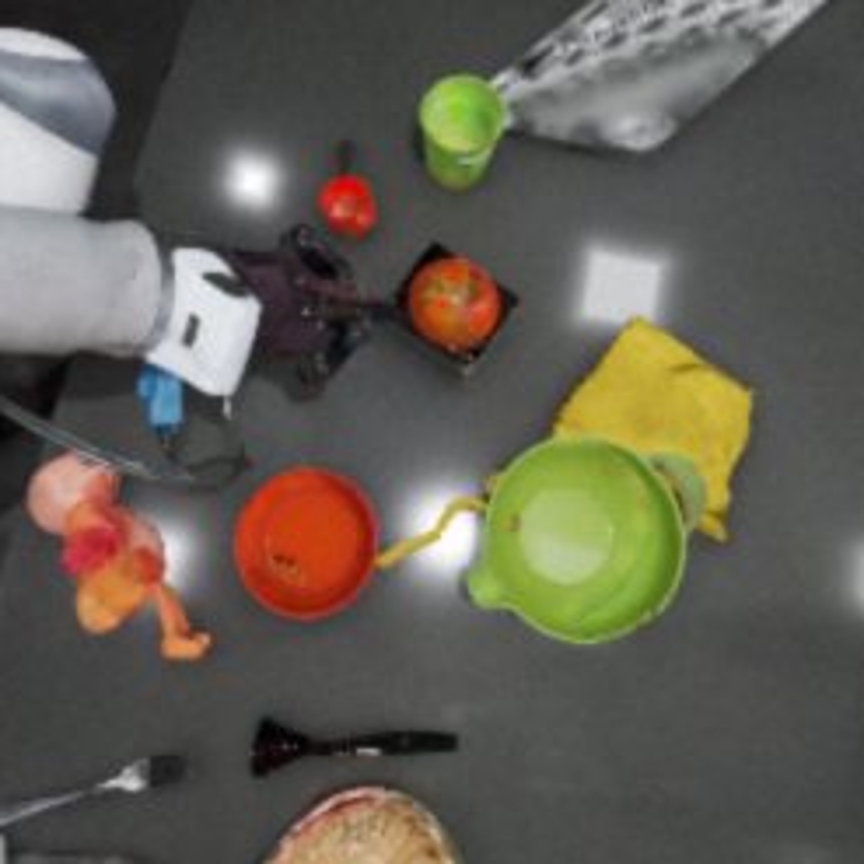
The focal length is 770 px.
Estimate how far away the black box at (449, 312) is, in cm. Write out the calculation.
Physical span ≈ 11.1 cm
Edge pixels: (403, 280), (492, 343)
Span in the image = √((492 − 403)² + (343 − 280)²) = 109 px
Distance from the camera = focal length × physical span ÷ span in the image = 770 × 11.1 ÷ 109 = 78.4 cm
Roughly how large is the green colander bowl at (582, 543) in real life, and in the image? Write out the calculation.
Physical span ≈ 19.0 cm
Edge pixels: (490, 496), (681, 569)
Span in the image = √((681 − 490)² + (569 − 496)²) = 204 px
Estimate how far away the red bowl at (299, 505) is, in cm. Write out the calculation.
Physical span ≈ 14.3 cm
Edge pixels: (306, 468), (306, 619)
Span in the image = 619 − 468 = 151 px
Distance from the camera = focal length × physical span ÷ span in the image = 770 × 14.3 ÷ 151 = 72.9 cm
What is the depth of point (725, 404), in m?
0.81
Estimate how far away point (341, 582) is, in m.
0.78
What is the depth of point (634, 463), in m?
0.75
